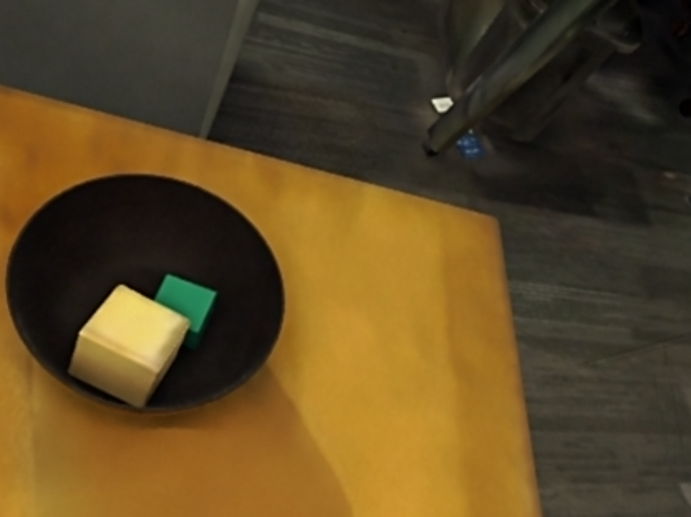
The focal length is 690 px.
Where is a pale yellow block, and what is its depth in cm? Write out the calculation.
Location: (108, 350)
Edge pixels: (103, 390), (150, 300)
Apparent span = √((150 - 103)² + (390 - 300)²) = 102 px
Actual span ≈ 6.5 cm
Distance from the camera = focal length · actual span / apparent span = 690 · 6.5 / 102 = 44.0 cm
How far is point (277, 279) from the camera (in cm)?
47.4
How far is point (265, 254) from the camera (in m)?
0.48
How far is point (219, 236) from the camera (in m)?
0.50
